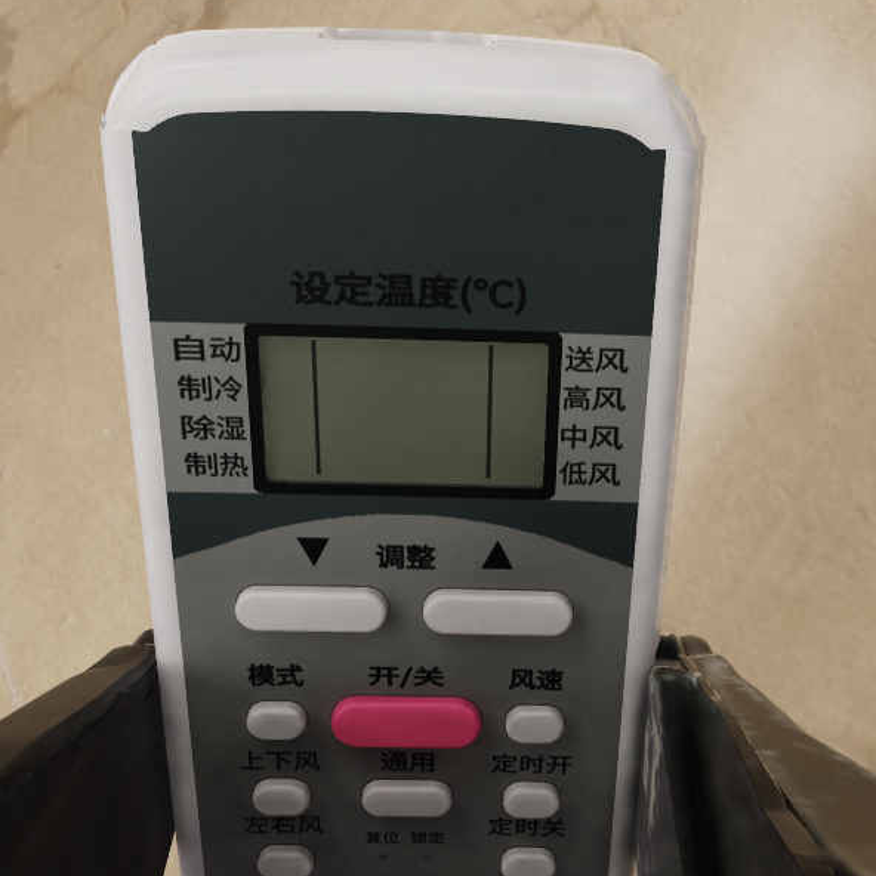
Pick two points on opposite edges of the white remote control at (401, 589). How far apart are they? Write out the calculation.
True span ~ 5.1 cm
Edge pixels: (148, 584), (664, 595)
Apparent span = sqrt((664 - 148)**2 + (595 - 584)**2) = 516 px
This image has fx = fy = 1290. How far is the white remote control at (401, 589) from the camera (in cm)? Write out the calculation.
Distance = focal length * true span / apparent span = 1290 * 5.1 / 516 = 12.7 cm
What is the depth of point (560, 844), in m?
0.14
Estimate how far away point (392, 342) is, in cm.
11.7
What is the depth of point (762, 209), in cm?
27.5
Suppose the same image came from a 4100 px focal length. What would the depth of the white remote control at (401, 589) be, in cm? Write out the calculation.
Distance = focal length * true span / apparent span = 4100 * 5.1 / 516 = 40.5 cm
